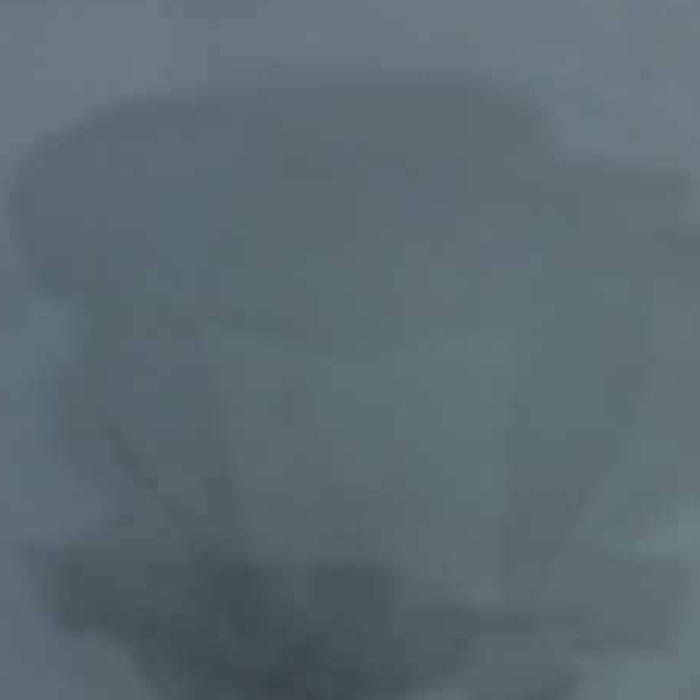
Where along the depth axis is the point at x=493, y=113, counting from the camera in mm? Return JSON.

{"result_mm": 92}

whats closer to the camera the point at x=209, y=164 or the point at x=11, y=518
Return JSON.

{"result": "point at x=209, y=164"}

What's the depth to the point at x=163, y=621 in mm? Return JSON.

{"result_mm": 121}

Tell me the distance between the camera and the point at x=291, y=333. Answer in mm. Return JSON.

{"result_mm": 104}

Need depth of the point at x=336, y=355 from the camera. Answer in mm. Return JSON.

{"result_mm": 104}

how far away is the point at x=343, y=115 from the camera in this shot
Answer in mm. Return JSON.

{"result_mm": 95}

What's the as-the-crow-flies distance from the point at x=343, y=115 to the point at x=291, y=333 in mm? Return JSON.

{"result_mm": 39}

